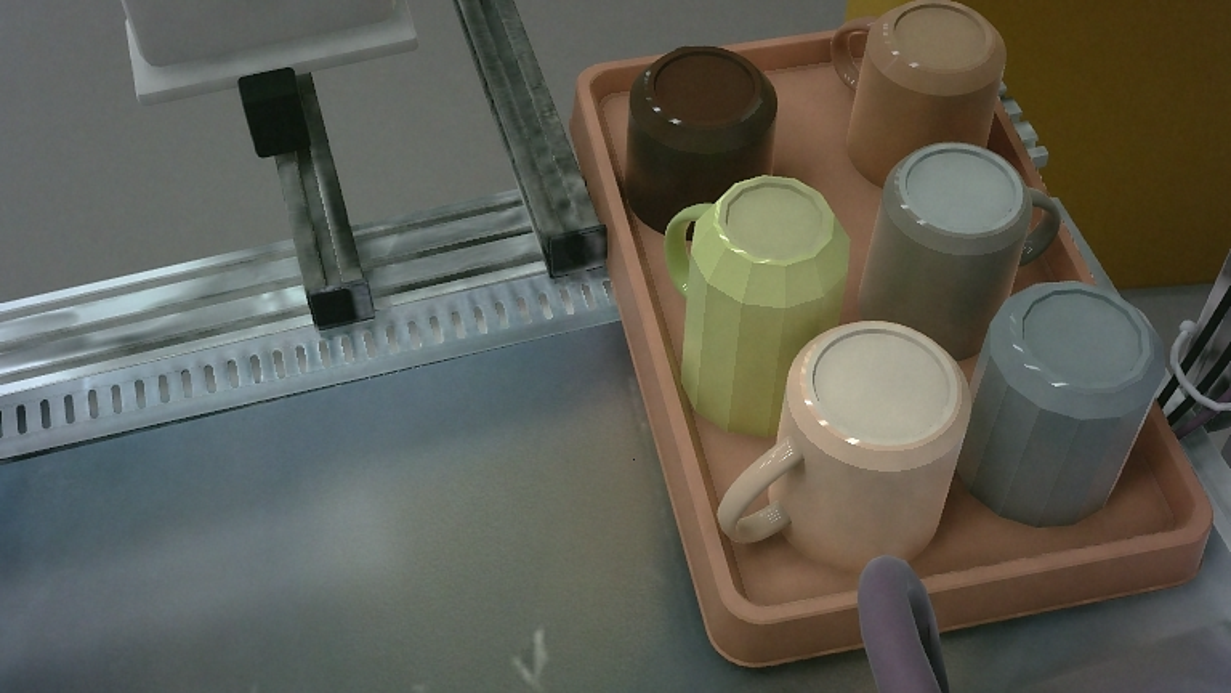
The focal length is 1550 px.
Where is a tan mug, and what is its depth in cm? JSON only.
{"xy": [906, 103], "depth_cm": 77.1}
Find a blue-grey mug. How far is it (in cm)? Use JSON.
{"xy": [1087, 352], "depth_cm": 64.1}
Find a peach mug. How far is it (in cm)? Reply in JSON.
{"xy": [827, 486], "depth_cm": 63.7}
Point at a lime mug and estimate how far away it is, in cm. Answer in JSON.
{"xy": [730, 366], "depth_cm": 68.8}
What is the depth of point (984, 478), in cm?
68.9
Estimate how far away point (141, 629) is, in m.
0.692
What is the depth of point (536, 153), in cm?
84.1
